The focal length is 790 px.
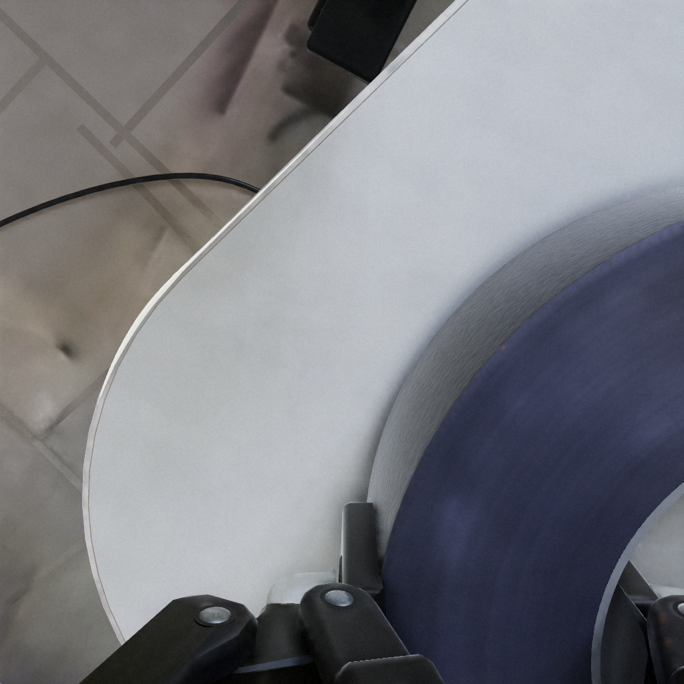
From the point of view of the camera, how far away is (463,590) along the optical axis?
0.427 feet

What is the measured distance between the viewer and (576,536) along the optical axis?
0.421 ft

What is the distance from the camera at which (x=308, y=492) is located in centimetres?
18.0

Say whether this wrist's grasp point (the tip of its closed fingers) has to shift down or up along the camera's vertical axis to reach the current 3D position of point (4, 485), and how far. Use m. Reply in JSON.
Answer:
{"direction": "down", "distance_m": 0.133}

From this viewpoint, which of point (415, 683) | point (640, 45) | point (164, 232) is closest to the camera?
point (415, 683)

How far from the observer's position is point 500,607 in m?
0.131

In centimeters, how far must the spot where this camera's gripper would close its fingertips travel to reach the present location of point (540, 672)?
3.7

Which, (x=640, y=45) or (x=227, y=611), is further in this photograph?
(x=640, y=45)

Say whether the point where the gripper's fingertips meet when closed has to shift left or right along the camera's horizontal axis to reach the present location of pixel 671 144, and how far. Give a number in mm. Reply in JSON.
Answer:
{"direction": "right", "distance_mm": 43}

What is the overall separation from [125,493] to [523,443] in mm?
97

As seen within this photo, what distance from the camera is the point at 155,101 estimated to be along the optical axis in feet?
2.916

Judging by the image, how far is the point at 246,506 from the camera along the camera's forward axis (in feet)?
0.592

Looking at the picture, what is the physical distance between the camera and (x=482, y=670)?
133 mm

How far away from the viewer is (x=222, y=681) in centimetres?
10.9

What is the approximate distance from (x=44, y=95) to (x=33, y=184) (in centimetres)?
10.1

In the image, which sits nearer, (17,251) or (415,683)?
(415,683)

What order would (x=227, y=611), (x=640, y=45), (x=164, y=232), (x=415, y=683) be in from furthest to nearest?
(x=164, y=232) → (x=640, y=45) → (x=227, y=611) → (x=415, y=683)

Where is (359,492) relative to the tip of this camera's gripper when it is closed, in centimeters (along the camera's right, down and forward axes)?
(-2.2, -0.9, 1.3)

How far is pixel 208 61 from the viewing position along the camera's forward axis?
34.67 inches

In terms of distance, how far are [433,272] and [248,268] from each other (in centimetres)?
4.0

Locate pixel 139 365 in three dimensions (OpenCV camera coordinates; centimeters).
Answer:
(-4.5, 0.5, 17.5)

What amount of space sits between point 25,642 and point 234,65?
2.494 feet

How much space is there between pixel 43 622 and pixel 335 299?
98.6 cm

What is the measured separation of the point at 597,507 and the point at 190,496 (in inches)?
3.65

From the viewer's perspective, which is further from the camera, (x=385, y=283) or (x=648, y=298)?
(x=385, y=283)

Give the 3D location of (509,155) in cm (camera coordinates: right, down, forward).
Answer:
(3.5, -3.9, 16.6)

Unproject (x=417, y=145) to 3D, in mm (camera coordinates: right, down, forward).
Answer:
(16, -41, 166)
